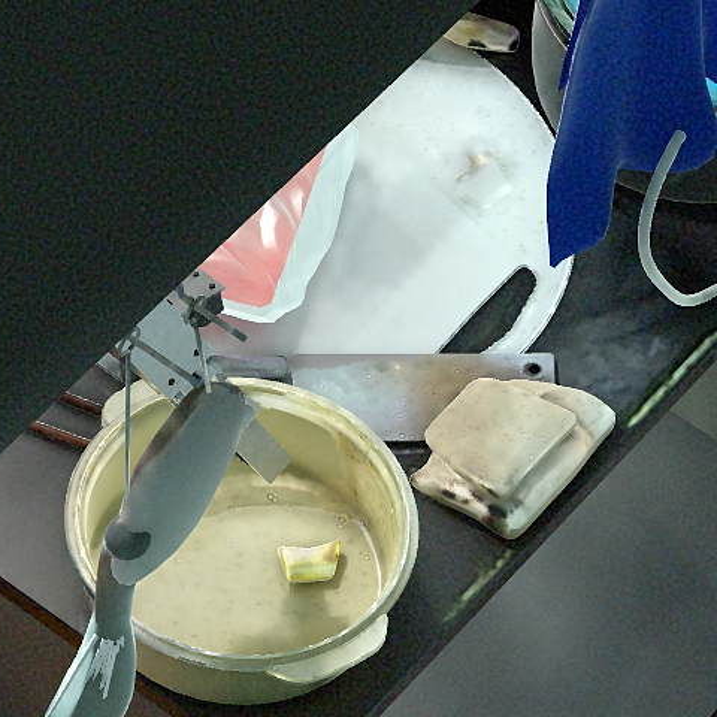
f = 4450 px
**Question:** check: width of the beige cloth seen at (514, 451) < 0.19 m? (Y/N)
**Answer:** Y

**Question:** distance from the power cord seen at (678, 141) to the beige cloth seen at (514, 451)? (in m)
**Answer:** approx. 0.27 m

